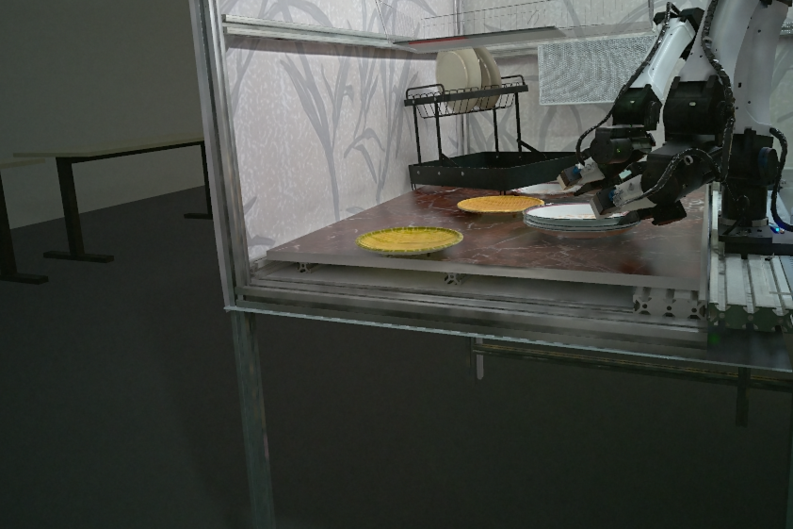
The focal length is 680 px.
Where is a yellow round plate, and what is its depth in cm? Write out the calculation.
Location: (434, 240)
Endpoints: (355, 241), (460, 241)
Apparent size = 460 − 355 = 105 px
Real size ≈ 17.2 cm
Distance = focal length × real size ÷ apparent size = 680 × 17.2 ÷ 105 = 111.4 cm
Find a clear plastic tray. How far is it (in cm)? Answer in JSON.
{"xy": [518, 10], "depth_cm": 85.3}
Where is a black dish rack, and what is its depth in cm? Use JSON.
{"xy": [477, 170], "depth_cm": 159.0}
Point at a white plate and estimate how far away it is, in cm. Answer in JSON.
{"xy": [577, 236], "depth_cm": 112.0}
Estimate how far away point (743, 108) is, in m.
1.01
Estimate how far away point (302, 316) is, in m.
1.08
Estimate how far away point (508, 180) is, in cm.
152.0
